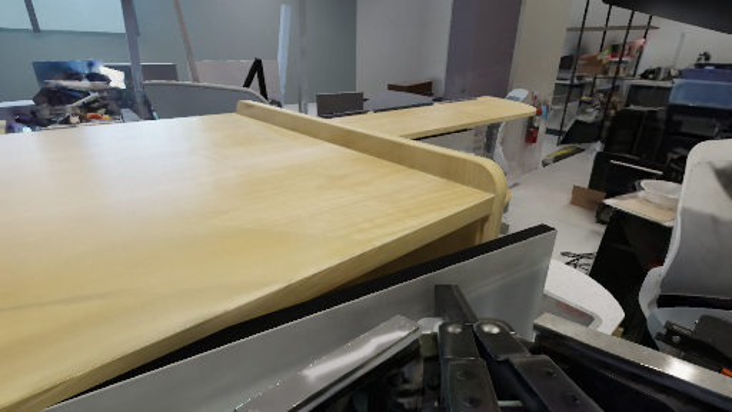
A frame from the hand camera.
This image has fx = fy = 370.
**Question:** vertical offset of pixel (222, 159) from the tool axis in the gripper's own frame? No need to be exact. Reply in plain English.
**Answer:** In the tool frame, the up-or-down offset from the tool line to pixel (222, 159) is 2 in up.

**Question:** What is the projected distance from the fingertips to pixel (401, 265) along the approach direction? No need to be exact. Reply in plain English.
**Answer:** The axial distance from the jaws to pixel (401, 265) is 6 in.

**Question:** For this frame, decide whether the end effector is aligned with pixel (401, 265) to within 0.6 in. (yes/no)
**Answer:** No

**Question:** In which lateral direction, left or right, does pixel (222, 159) sit relative to the gripper? Reply in plain English.
**Answer:** Pixel (222, 159) lies to the gripper's left.

**Question:** How far from the tips of my gripper is pixel (272, 169)? No need to be exact. Reply in plain English.
**Answer:** Measured from the fingertips, pixel (272, 169) is 6 in away.

